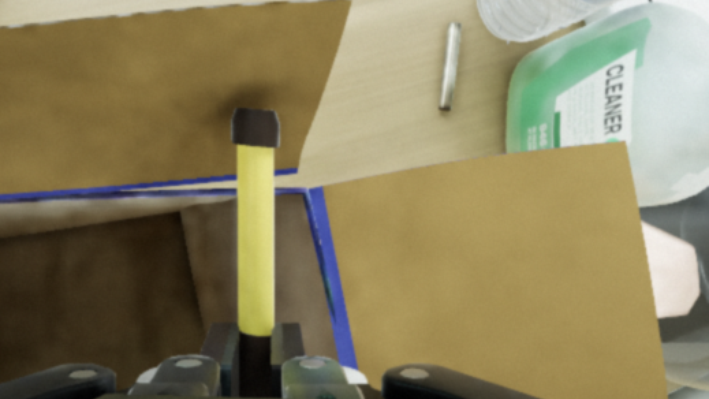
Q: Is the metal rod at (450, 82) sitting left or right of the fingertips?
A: right
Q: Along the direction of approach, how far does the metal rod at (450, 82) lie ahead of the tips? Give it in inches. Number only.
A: 12.7
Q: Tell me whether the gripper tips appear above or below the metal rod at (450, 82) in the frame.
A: below
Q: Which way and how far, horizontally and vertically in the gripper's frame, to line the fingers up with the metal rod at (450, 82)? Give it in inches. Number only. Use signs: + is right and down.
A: (5.0, -3.8)
